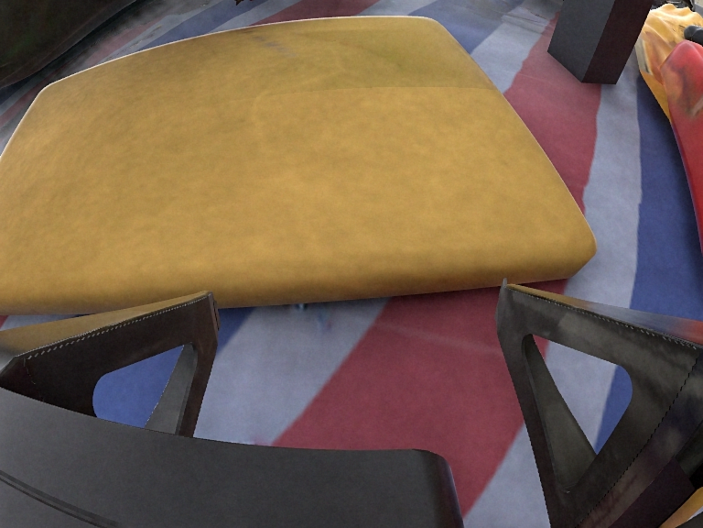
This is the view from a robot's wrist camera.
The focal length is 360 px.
Input: Camera distance of the spot at pixel x=667, y=225, in metres? No need to be exact. Leave out the unit.
Output: 0.16
Input: Camera distance of the spot at pixel x=501, y=275, in metres? No need to be exact. Leave out the unit.
Output: 0.13
Input: Camera distance of the spot at pixel x=500, y=123, in metres? No need to be exact. Leave out the unit.
Output: 0.16
Input: Camera distance of the spot at pixel x=276, y=117, in metres? No need to be exact. Leave out the unit.
Output: 0.16
